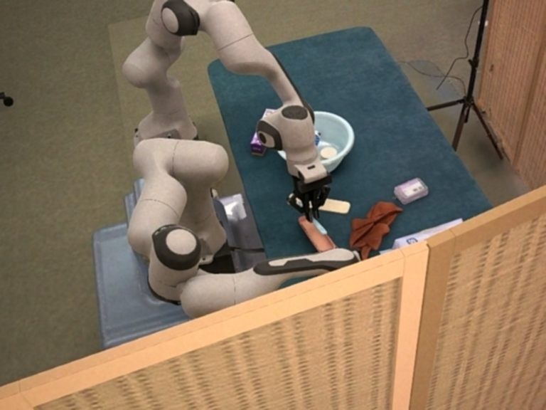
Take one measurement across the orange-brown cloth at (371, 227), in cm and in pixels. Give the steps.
Real size ≈ 9.8 cm
Edge pixels: (358, 218), (384, 236)
Size in the image = √((384 − 358)² + (236 − 218)²) = 32 px
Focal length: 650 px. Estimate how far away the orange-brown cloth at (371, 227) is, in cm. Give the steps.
Depth = focal length × real size / size in the image = 650 × 9.8 / 32 = 199.1 cm
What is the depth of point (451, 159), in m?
2.09
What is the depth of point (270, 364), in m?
0.81
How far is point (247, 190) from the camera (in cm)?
209.2
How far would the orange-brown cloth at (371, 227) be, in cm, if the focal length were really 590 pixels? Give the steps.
Depth = focal length × real size / size in the image = 590 × 9.8 / 32 = 180.7 cm
